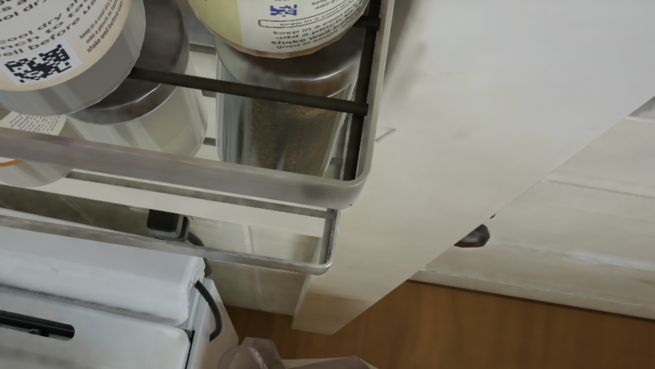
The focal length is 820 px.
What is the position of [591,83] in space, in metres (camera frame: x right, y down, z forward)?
(0.084, -0.032, 0.262)

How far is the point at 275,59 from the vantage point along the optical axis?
215 mm

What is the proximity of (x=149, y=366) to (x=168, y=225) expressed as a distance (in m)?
0.155

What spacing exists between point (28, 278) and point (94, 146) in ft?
1.959

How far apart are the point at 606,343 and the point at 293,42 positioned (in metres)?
1.685

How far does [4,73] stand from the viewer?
15.0 cm

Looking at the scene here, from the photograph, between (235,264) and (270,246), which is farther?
(235,264)

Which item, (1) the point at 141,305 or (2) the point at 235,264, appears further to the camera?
(2) the point at 235,264

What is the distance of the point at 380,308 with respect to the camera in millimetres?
1696

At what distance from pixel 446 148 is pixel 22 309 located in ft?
1.667

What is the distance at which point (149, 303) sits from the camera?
0.715 m

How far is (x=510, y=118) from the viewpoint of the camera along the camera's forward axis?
30.4cm

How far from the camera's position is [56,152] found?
0.171 m

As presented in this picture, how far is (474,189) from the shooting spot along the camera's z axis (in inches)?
16.10

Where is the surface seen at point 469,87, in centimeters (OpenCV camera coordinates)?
(4.9, -3.3, 28.0)

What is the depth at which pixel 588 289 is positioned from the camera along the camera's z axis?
1539 millimetres

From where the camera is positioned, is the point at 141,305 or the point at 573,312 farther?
the point at 573,312

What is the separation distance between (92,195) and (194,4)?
447 mm

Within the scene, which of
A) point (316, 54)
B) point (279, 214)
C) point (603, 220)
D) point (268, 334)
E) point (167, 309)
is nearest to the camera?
point (316, 54)

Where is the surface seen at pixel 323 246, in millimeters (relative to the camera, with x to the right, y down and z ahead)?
(-2, 23, 306)

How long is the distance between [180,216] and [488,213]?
0.285 meters

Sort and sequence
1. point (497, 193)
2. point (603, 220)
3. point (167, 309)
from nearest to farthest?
point (497, 193), point (167, 309), point (603, 220)

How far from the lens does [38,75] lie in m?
0.153
